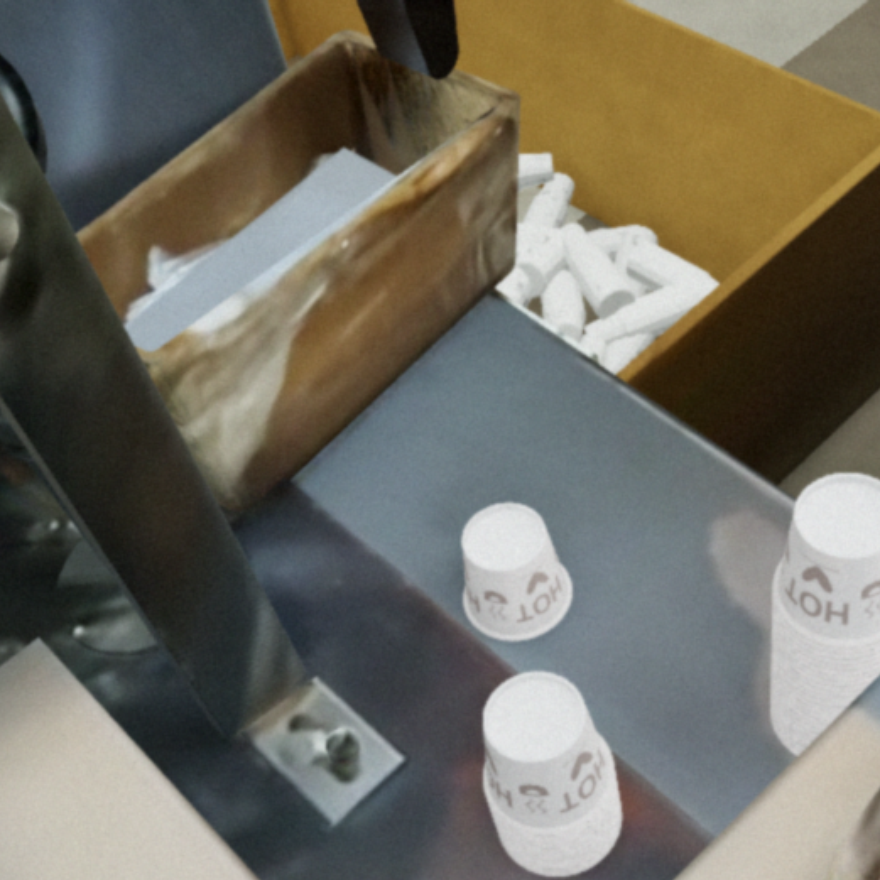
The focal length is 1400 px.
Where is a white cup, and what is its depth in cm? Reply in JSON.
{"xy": [512, 581], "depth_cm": 57.0}
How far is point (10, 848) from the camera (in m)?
0.36
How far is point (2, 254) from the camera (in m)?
0.37
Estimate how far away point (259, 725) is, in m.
0.57
